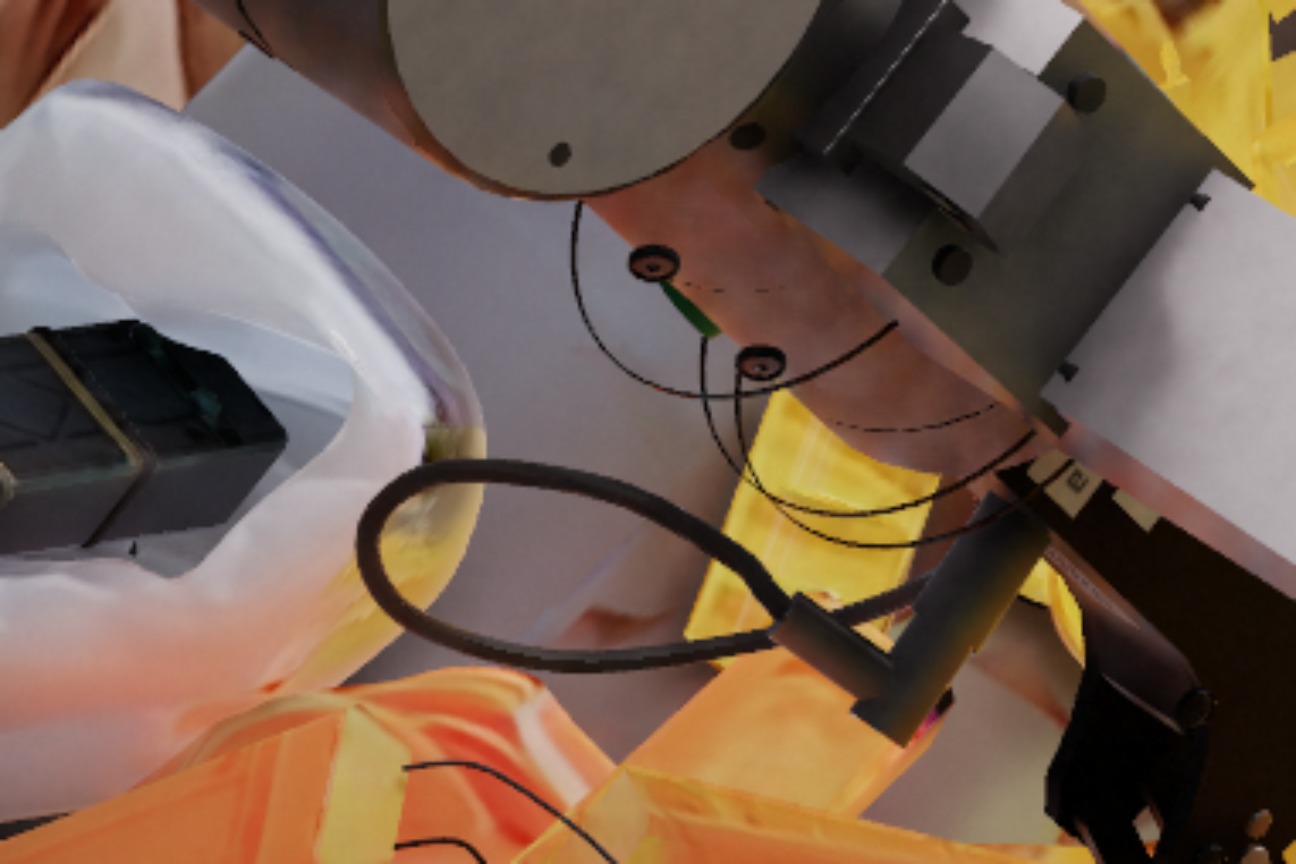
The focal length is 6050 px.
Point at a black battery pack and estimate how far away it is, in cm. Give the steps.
Pixel: (188, 426)
Opposite edges: (129, 320), (147, 537)
Size in the image = sqrt((147 - 129)^2 + (537 - 320)^2) = 218 px
Real size: about 3.8 cm
Depth = focal length * real size / size in the image = 6050 * 3.8 / 218 = 105.5 cm
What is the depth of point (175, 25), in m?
1.345
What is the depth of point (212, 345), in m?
1.048
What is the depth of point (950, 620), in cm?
73.2
